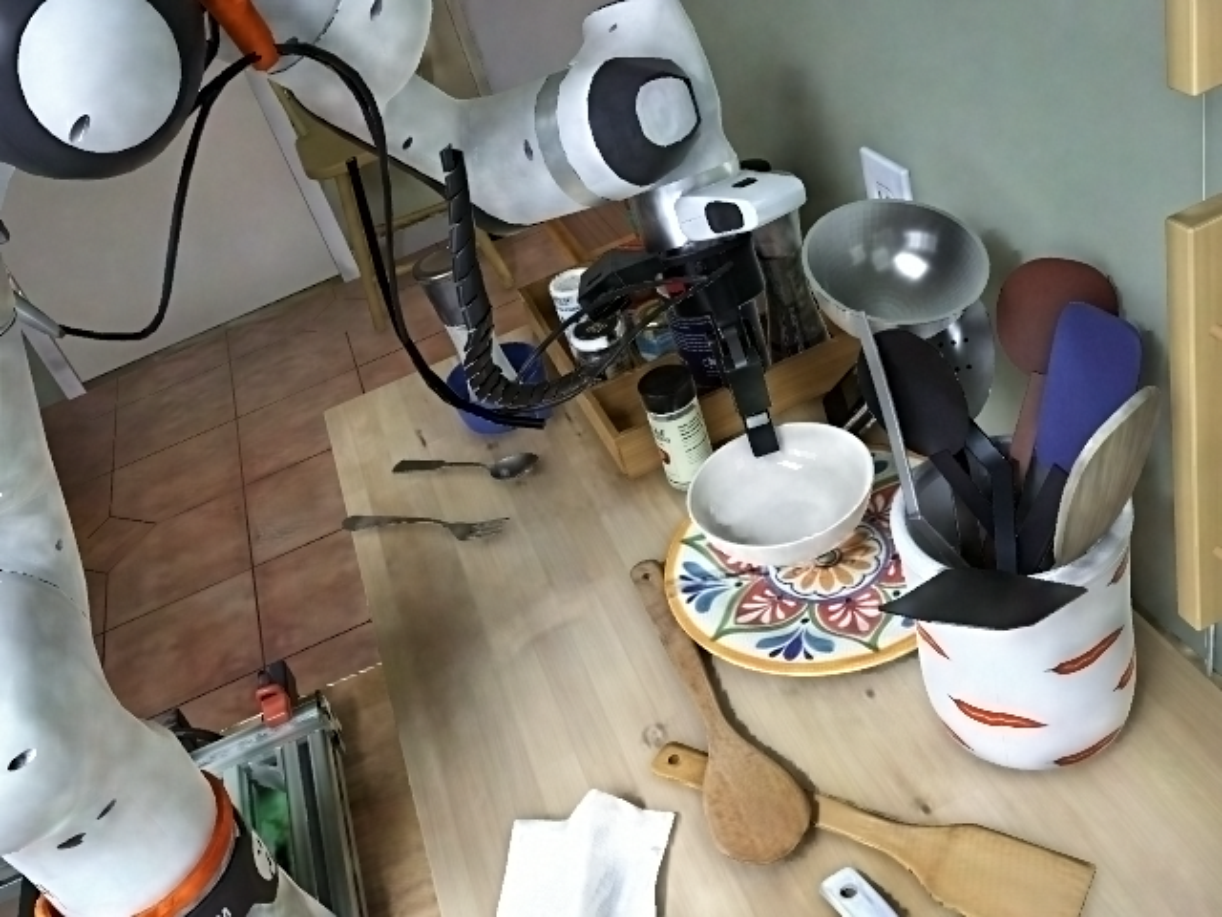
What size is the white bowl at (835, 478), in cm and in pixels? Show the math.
Physical size ≈ 14.4 cm
Edge pixels: (687, 493), (870, 493)
Size in pixels = 870 − 687 = 183 px
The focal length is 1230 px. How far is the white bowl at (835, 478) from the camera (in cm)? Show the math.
Distance = focal length × physical size / size in pixels = 1230 × 14.4 / 183 = 96.8 cm
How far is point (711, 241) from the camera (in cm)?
91.6
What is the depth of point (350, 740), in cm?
108.0
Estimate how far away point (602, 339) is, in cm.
119.7
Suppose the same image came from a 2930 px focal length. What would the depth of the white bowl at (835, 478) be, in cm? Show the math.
Distance = focal length × physical size / size in pixels = 2930 × 14.4 / 183 = 230.6 cm
